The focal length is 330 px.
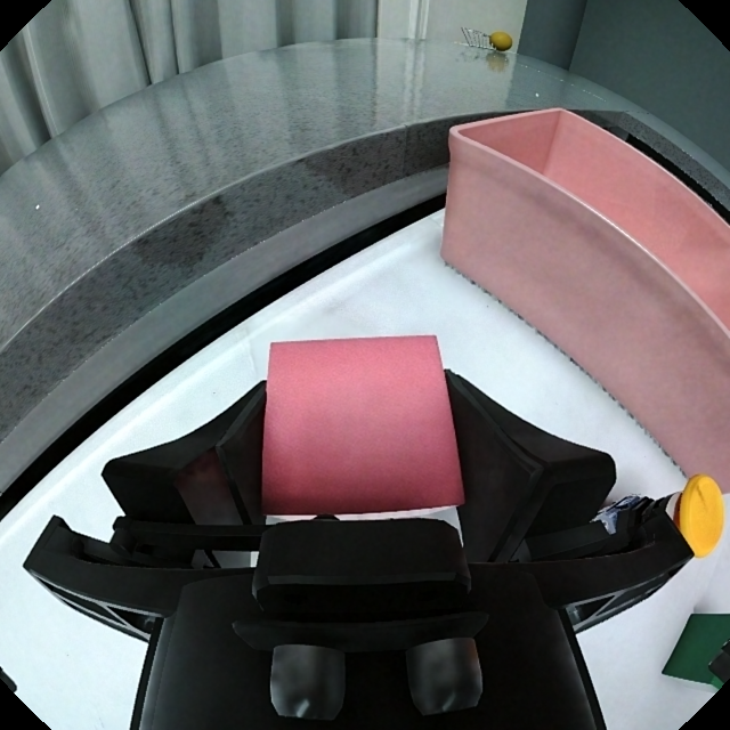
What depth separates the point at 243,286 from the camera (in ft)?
0.66

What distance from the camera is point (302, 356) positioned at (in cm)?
11.1

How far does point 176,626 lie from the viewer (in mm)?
27

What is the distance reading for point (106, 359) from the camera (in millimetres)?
154

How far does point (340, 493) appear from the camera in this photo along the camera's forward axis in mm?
90

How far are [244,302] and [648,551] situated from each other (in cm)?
25.3

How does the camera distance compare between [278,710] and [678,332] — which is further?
[678,332]

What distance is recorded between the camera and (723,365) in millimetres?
97

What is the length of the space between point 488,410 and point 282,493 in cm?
6.4

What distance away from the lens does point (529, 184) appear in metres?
0.13

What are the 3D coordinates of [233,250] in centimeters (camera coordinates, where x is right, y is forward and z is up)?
(-6.8, 15.4, 5.9)

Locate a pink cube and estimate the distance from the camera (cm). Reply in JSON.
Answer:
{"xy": [346, 398], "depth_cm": 10.4}

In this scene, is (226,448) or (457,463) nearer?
(226,448)

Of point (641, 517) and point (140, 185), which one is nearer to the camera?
point (641, 517)

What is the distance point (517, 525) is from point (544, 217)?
152 millimetres

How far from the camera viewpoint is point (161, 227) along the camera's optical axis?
0.380ft

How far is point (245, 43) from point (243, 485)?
0.85m

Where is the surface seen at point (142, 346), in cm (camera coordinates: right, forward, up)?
(-13.5, 16.9, 1.1)
